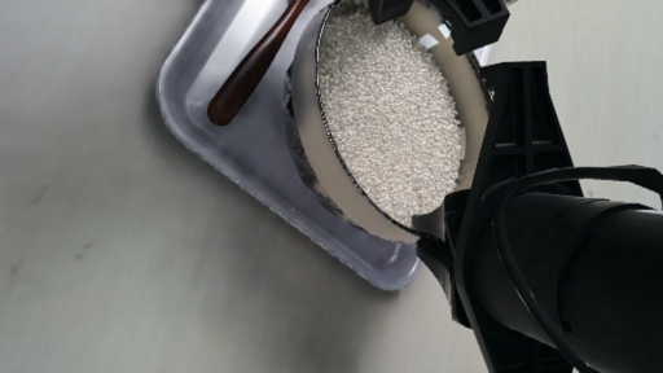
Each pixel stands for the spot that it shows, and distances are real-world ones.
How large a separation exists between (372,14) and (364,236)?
0.423 ft

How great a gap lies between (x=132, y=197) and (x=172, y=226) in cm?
2.4

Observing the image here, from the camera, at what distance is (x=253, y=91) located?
359mm

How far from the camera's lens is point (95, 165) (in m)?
0.307

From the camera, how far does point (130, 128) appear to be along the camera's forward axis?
1.055 feet

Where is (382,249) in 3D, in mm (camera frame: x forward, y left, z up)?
(403, -31, -38)

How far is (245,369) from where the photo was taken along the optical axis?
13.01 inches

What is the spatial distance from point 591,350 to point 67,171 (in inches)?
8.99

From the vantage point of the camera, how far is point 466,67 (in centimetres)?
39.5

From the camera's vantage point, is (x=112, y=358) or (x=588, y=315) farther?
(x=112, y=358)

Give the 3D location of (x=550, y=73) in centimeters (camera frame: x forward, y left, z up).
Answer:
(57.9, -19.3, 10.0)

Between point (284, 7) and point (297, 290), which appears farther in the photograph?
point (284, 7)

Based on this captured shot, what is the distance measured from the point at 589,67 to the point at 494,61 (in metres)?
0.151

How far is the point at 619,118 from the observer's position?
0.640 meters

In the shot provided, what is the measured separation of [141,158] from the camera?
32.2 cm

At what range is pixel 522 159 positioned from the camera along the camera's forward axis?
26.9 cm

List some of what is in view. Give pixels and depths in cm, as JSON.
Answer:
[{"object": "dark red wooden spoon", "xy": [223, 114], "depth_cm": 34.5}]

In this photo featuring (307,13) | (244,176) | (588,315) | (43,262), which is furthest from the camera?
(307,13)
